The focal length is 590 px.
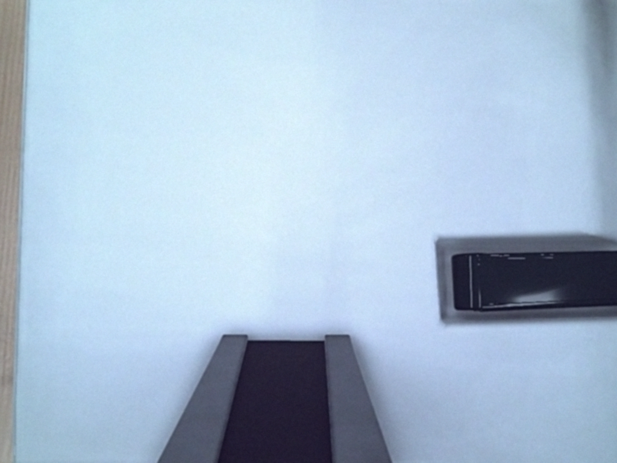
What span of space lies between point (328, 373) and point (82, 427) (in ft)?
0.15

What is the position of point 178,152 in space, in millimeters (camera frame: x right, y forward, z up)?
(-24, 109, 15)

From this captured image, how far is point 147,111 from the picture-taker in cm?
11.0

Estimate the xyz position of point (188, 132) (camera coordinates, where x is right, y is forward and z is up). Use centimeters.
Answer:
(-2.2, 10.9, 1.8)

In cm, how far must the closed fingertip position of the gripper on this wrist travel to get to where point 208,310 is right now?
2.1

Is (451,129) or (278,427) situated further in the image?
(451,129)

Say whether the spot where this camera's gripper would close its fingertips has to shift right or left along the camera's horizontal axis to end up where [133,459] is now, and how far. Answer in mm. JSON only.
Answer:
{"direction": "left", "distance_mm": 26}

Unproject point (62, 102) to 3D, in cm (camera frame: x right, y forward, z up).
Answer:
(-4.6, 11.0, 2.4)

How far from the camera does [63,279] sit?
0.347 feet

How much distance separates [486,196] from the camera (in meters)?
0.11

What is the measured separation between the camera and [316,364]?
9.4 cm

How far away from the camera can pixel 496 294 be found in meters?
0.10

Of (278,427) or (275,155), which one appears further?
(275,155)

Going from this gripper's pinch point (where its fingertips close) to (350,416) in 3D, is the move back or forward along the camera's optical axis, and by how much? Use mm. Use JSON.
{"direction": "back", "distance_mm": 26}

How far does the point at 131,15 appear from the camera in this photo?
4.40 inches

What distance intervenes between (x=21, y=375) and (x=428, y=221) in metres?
0.08

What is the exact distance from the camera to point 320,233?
10.7 centimetres

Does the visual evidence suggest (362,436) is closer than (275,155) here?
Yes

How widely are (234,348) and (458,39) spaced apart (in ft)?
0.23

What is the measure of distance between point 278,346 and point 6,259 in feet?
0.64

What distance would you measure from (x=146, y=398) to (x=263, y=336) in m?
0.02

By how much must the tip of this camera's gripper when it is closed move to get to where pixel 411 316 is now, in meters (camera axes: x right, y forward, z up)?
(0.022, 0.001, 0.014)

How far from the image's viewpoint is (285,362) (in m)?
0.10

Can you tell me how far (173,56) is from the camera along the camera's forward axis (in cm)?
11.1

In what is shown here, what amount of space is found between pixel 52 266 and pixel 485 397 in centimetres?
8.0
